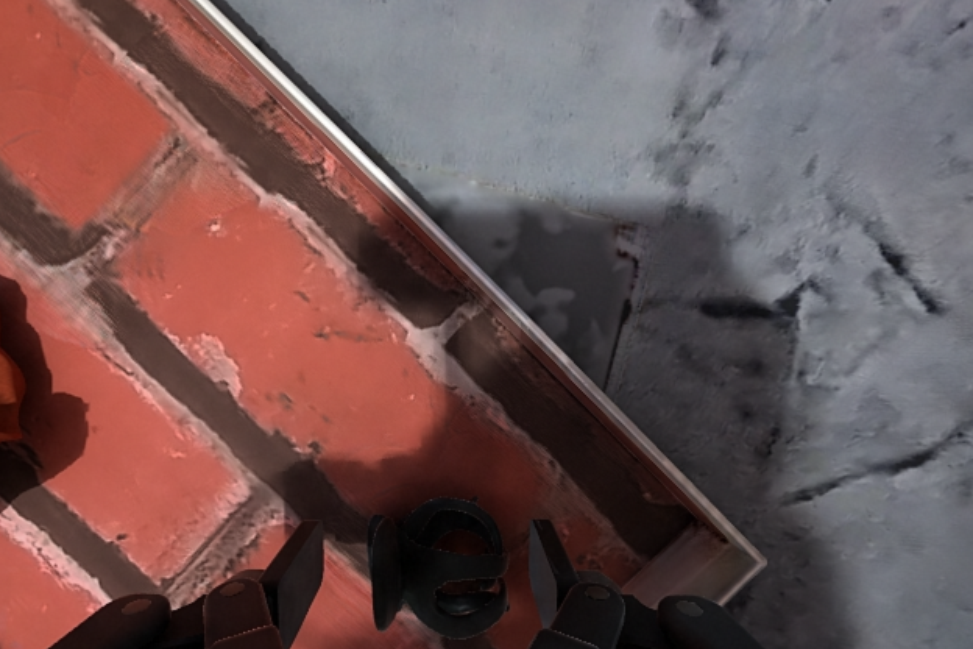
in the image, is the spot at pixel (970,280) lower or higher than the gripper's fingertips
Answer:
Higher.
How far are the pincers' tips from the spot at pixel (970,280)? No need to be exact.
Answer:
About 23 cm.
